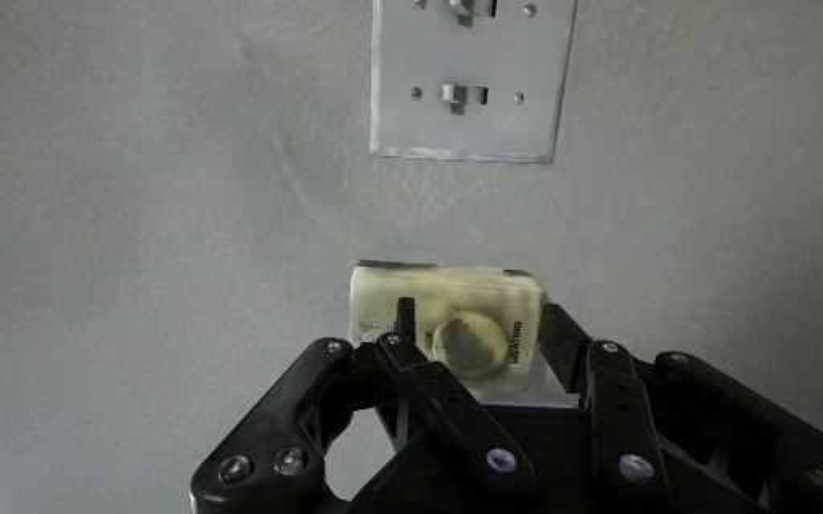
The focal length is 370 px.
fingertips to pixel <523, 172> under 5 centimetres? Reply YES or NO.
Answer:
NO
fingertips to the thermostat dial under 8 centimetres? Reply YES or NO.
Answer:
YES
fingertips to the light switch near <478, 93> under 7 centimetres? Reply YES or NO.
Answer:
NO
fingertips to pixel <458, 302> under 2 centimetres? Reply YES or NO.
Answer:
NO
